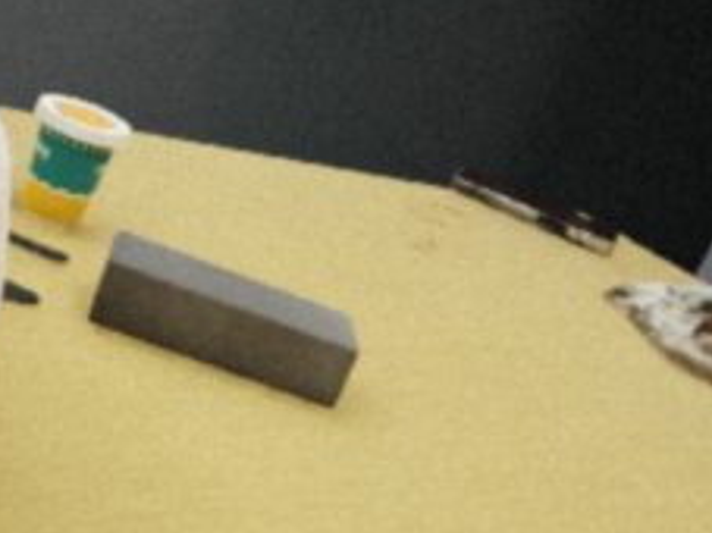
Can you tell how far the crumpled cloth at (x=669, y=315) is from the camera, in centimetres? Round it. Spell it out.
one hundred eight centimetres
Roughly how far is pixel (x=704, y=434) from the dark gray eraser at (x=164, y=277) in the actual scene, in centimetres? Round it. Spell it out.
thirty-eight centimetres
Tell me which of pixel (x=211, y=227) and the dark gray eraser at (x=164, y=277) sits nearer to the lens.
the dark gray eraser at (x=164, y=277)
Between the crumpled cloth at (x=669, y=315) and pixel (x=139, y=321), how far is it, in centimetres? Round it. Spell it out.
fifty-six centimetres
How much distance separates the camera from the teal yellow clay tub at (x=64, y=183), in centimetres? Round it. Spell it out.
seventy-four centimetres
How far is pixel (x=450, y=528) from where the picture was taken, in centimetres? Round it. Spell it out.
fifty-eight centimetres
Which of pixel (x=139, y=321) and pixel (x=704, y=434) is the camera farther from?
pixel (x=704, y=434)
So how far away from us is pixel (x=186, y=493) in this picture, in centimetres? Round it. Spell it out.
fifty-two centimetres
